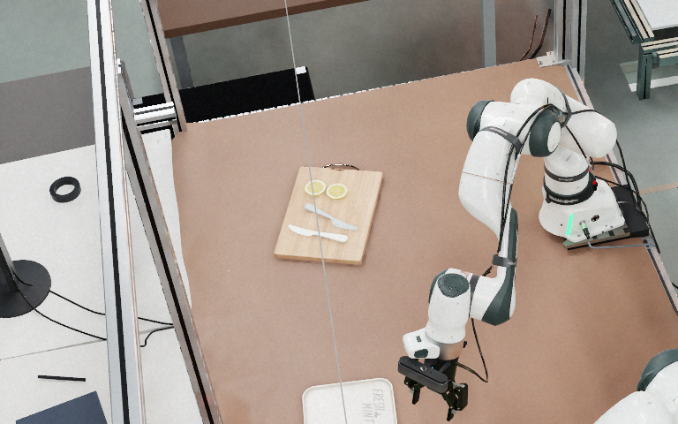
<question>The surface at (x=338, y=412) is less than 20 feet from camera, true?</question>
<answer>Yep.</answer>
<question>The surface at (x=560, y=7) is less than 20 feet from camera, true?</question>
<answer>Yep.</answer>
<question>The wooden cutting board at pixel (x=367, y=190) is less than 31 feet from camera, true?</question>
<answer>Yep.</answer>
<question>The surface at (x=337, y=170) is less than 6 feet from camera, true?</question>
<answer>Nope.</answer>
